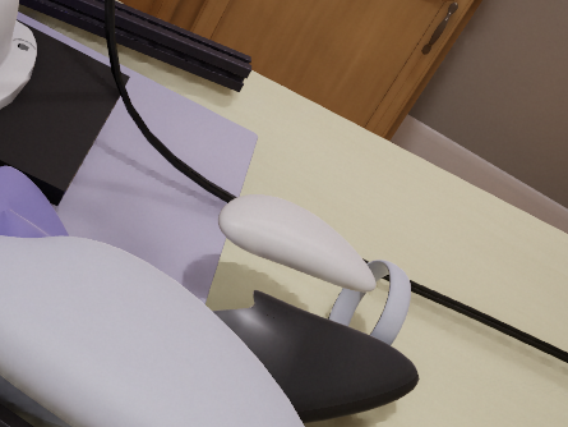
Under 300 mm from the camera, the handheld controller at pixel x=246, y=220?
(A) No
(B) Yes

A

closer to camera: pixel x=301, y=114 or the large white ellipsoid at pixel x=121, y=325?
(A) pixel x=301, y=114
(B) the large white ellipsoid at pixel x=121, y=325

B

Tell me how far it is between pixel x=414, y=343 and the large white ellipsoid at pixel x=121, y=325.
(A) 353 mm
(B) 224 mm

A

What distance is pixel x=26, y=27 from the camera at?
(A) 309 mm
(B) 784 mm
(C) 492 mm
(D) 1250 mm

B

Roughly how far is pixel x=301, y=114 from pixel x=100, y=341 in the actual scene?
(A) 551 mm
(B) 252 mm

A

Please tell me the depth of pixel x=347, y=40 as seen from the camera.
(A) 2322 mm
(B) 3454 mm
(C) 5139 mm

A

